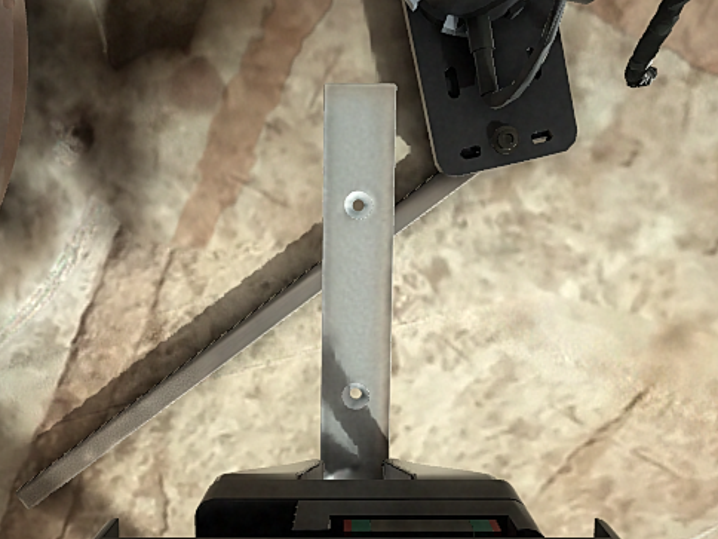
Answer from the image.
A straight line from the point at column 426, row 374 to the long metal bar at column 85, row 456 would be 198 mm long.
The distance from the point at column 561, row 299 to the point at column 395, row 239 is 97 mm.
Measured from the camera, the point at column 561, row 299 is 306 mm away.
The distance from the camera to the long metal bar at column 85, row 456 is 311 mm.
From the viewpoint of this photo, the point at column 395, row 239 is 306 mm away.
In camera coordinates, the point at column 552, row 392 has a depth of 312 mm.
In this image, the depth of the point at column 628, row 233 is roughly 301 mm.
